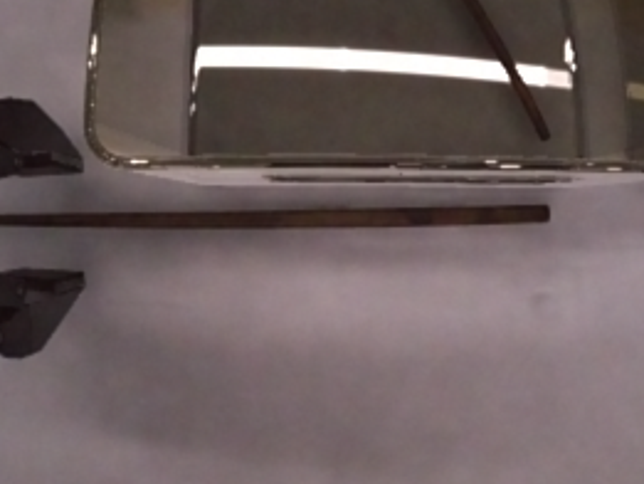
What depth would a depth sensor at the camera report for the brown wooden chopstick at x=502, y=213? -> 16.5 cm
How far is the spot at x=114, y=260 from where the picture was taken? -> 17.2 cm
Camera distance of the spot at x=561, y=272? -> 17.4 cm
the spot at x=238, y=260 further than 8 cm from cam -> Yep
